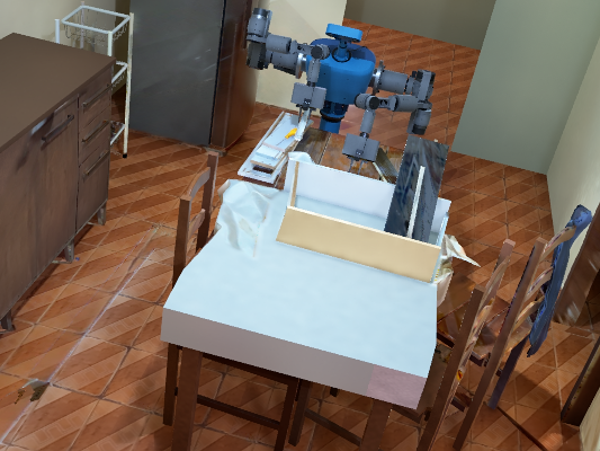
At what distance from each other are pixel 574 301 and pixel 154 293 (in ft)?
6.896

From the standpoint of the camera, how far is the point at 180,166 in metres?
4.716

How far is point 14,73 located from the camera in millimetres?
3284

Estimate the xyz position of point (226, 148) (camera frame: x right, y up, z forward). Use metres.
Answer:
(-0.475, 0.501, 5.019)

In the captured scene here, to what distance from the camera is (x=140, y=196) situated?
4350 mm

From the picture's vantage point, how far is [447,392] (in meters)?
2.519

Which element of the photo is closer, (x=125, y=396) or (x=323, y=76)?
(x=125, y=396)

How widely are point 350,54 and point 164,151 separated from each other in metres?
1.769

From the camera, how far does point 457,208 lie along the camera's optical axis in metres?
4.856

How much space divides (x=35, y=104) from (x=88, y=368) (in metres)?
1.091

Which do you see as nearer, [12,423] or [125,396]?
[12,423]

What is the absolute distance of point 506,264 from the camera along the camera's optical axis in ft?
8.281

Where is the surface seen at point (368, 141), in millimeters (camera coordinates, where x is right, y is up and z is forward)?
(275, 336, 3100)

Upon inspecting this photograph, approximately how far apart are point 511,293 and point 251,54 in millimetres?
1890

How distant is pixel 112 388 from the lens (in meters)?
3.113

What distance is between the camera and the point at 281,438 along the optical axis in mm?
2868

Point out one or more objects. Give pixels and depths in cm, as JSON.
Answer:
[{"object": "wooden chair", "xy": [510, 319], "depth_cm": 278.6}, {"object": "flat panel", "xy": [409, 200], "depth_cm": 286.7}]

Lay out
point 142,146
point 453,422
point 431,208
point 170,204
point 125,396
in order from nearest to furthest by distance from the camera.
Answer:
1. point 431,208
2. point 125,396
3. point 453,422
4. point 170,204
5. point 142,146
